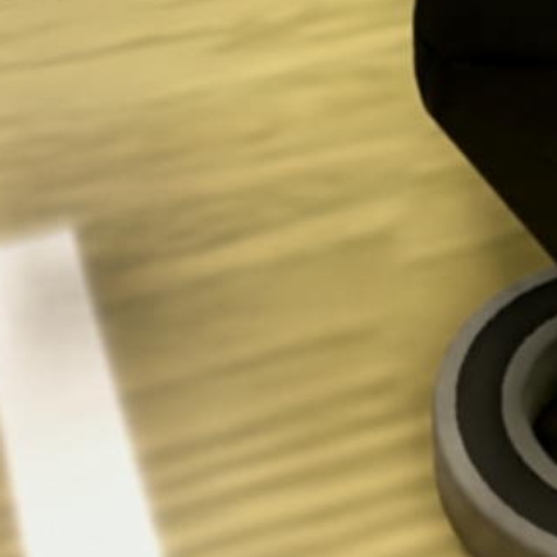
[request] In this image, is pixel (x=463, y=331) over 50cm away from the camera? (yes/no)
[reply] no
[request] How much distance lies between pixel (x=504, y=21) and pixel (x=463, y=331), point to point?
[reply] 8.5cm
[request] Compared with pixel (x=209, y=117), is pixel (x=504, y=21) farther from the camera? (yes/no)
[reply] no
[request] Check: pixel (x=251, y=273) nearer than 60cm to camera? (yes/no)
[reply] yes
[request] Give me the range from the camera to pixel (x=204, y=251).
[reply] 26.4cm
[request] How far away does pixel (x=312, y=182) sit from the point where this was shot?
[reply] 27.3cm
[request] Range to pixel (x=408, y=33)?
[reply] 29.7cm
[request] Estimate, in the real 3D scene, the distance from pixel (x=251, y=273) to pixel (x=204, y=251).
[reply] 0.9cm
